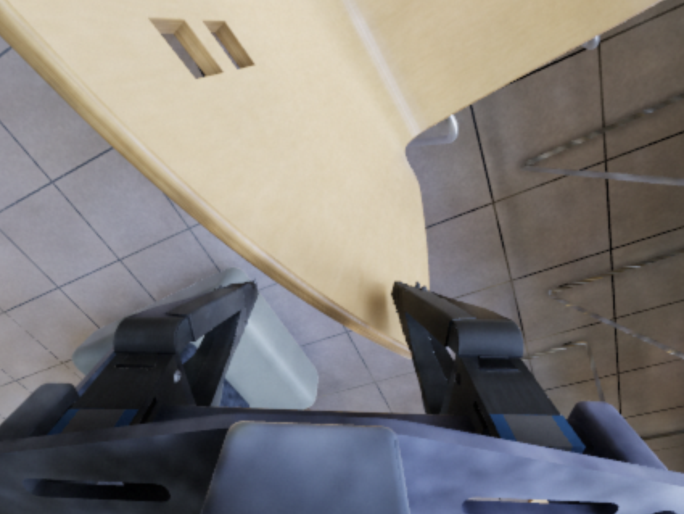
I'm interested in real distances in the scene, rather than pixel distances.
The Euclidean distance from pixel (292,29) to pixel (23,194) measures 120 cm.
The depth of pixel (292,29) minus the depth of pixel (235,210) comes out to 14 cm.
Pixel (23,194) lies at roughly 97 cm from the camera.
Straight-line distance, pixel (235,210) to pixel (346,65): 32 cm.
